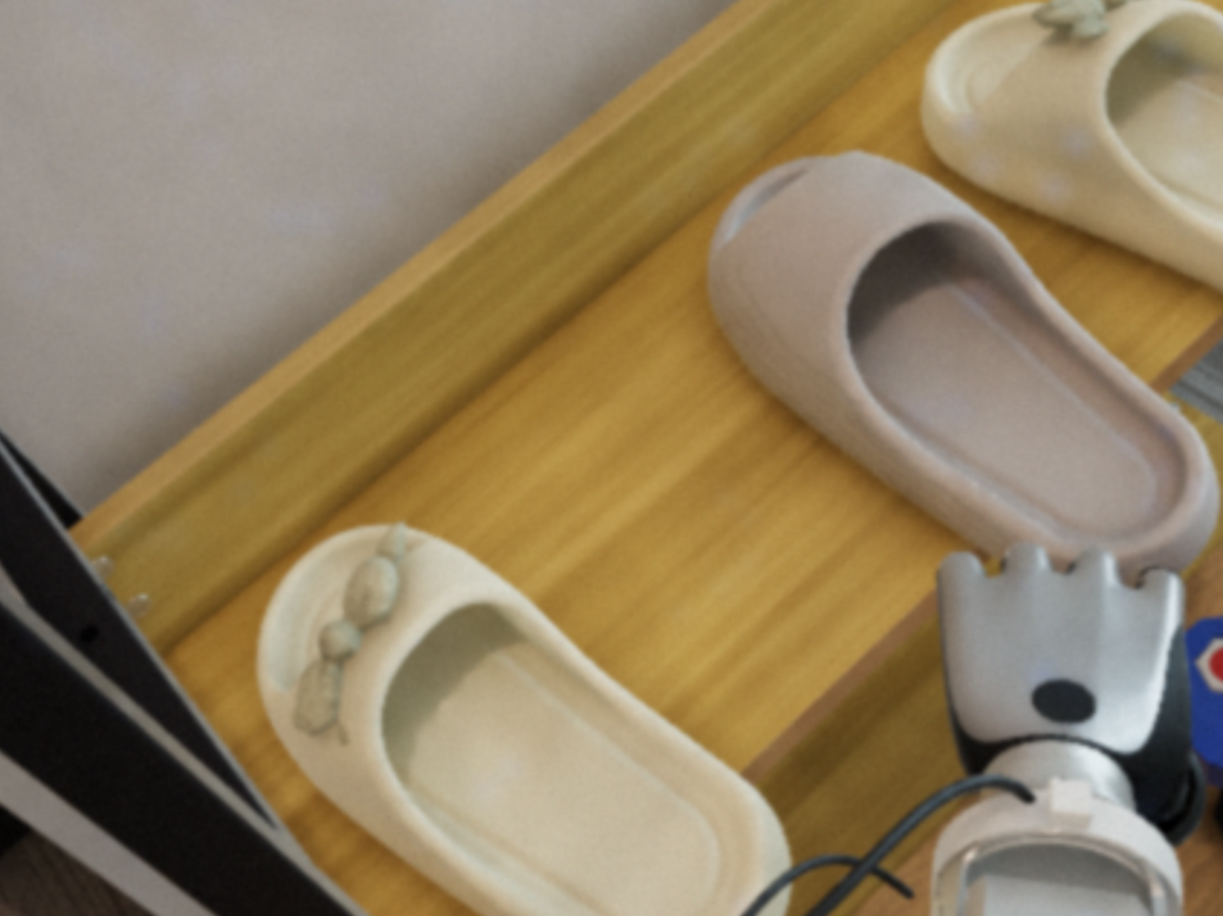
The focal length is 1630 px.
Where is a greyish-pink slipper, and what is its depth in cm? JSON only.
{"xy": [860, 238], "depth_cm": 64.7}
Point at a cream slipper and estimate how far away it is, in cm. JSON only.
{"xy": [1166, 122], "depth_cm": 71.1}
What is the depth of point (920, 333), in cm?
68.3
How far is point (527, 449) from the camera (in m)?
0.73
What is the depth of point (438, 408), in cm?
74.2
